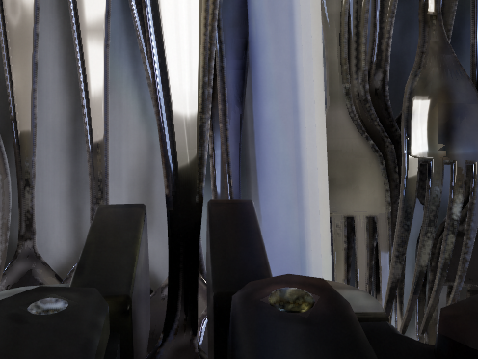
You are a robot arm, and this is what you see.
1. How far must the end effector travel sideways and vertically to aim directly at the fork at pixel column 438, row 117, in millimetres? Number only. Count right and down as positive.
61, -10
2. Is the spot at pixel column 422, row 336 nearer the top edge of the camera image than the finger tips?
no
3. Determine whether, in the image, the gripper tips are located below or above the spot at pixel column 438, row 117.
below
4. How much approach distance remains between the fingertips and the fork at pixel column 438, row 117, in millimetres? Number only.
66
